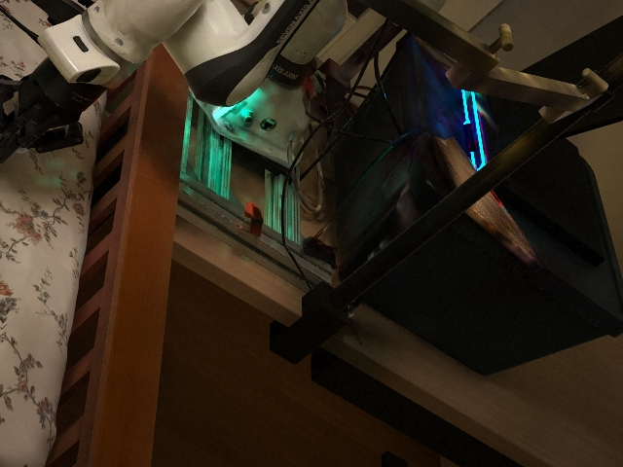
Identify whichever of point 618,404 and point 444,275 lies farther from the camera.
point 618,404
Along the viewing direction, how far away is point 423,368, in m?
1.9
Who's farther from the camera here, point 235,281 or point 228,397?
point 228,397
From point 444,275, how far is point 618,404, in m?
0.6
Report the depth value at point 409,111. Measure in m.
1.9
is point 20,3 closer than 4 m to the camera
Yes
Tell me how far it is between point 409,111 and point 235,281. Measure in m.
0.4
